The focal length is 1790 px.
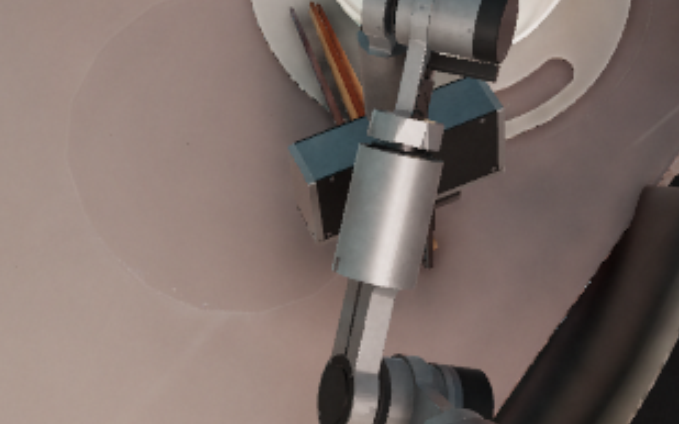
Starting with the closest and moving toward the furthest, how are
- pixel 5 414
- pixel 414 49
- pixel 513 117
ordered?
pixel 414 49 → pixel 5 414 → pixel 513 117

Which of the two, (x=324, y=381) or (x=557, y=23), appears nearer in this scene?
(x=324, y=381)

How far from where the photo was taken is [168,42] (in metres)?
1.541

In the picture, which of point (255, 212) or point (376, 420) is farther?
point (255, 212)

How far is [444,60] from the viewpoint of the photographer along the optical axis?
3.987 feet

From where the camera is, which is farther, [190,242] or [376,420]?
[190,242]

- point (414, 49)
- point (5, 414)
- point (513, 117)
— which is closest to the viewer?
point (414, 49)

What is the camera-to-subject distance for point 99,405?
1.438 m

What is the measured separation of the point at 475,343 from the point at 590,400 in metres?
0.123

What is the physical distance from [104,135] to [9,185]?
0.090 m

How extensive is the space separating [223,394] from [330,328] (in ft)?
0.341

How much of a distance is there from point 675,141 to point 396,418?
0.442 meters

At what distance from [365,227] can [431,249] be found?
0.851 feet

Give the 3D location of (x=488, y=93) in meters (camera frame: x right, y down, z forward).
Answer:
(0.113, -0.089, 1.350)

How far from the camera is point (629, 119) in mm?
1541

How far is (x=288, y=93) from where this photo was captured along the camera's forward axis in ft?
5.027

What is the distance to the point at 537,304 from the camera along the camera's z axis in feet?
4.870

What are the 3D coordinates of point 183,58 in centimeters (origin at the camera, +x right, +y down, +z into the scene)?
(-13.4, -13.2, 153.7)

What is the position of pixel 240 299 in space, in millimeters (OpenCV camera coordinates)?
(-82, 73, 1472)

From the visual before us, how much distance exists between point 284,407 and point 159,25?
0.353 meters

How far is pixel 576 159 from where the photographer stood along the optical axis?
5.010 feet

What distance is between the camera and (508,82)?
1542 millimetres

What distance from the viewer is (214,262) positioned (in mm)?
1481
